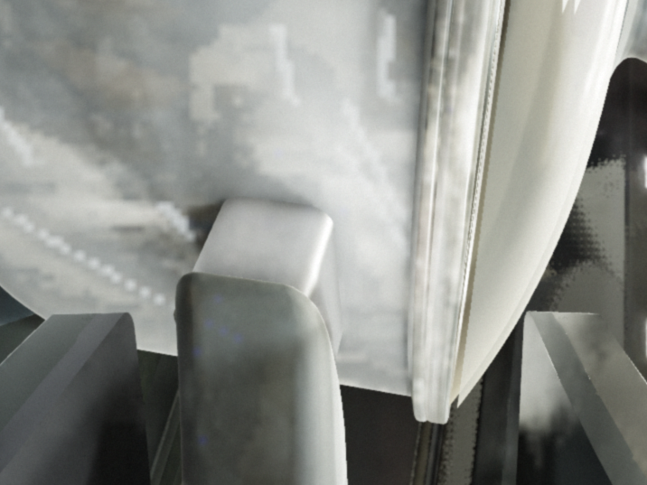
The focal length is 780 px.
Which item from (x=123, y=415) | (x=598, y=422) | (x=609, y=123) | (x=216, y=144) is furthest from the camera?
(x=609, y=123)

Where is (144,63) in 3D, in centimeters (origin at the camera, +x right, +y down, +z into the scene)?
(-2.1, -2.1, 9.0)

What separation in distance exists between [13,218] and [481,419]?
20.6 centimetres

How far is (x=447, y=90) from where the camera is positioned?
0.079 meters

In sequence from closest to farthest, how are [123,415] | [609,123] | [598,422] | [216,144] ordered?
[598,422]
[123,415]
[216,144]
[609,123]

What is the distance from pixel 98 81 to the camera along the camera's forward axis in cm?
9.3

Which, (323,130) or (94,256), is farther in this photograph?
(94,256)

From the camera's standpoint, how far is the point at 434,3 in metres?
0.076

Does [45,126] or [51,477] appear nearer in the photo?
[51,477]

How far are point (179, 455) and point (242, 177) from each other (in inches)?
7.56

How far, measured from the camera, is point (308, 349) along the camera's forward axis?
7.6 centimetres

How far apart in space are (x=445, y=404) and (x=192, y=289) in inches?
2.10

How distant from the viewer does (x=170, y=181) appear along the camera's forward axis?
9.9cm

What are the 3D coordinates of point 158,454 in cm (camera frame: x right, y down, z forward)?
(-5.2, 6.7, 25.0)

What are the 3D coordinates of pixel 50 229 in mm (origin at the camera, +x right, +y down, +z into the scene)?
(-38, -2, 111)

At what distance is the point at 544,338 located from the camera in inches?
2.60

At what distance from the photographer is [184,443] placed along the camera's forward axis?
7.1 centimetres

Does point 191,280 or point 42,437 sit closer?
point 42,437

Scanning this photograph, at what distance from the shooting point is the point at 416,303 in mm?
97

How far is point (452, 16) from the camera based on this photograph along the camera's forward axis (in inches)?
2.99

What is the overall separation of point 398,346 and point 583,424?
62 millimetres

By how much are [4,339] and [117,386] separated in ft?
0.392

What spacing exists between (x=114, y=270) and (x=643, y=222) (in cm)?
23.2
